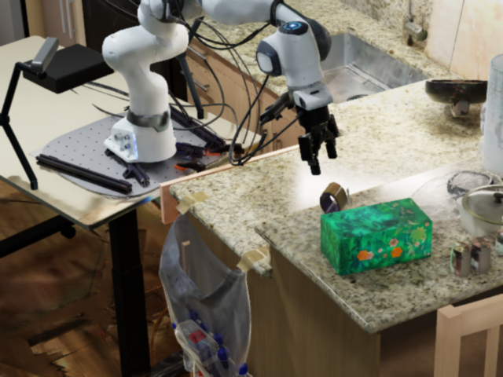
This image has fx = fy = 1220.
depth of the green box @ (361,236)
2.64 m, roughly.
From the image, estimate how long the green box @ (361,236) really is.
It comes to about 0.25 m.
